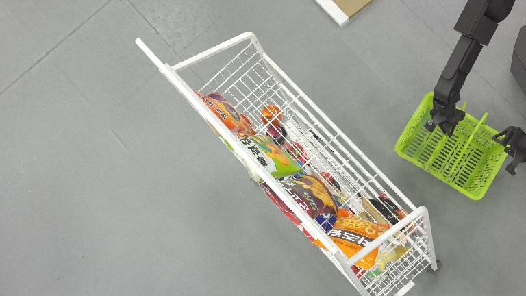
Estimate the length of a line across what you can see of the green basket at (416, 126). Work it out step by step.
Physical size ≈ 25.2 cm
Opposite edges: (435, 176), (471, 115)
Apparent size = sqrt((471 - 435)^2 + (176 - 115)^2) = 71 px
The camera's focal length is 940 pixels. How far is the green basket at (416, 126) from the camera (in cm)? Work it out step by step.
Depth = focal length * physical size / apparent size = 940 * 25.2 / 71 = 333.6 cm
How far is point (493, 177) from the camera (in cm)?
326.0
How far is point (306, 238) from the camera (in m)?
3.50
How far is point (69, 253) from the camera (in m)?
3.67
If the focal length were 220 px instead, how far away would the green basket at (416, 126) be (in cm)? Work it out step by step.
Depth = focal length * physical size / apparent size = 220 * 25.2 / 71 = 78.1 cm
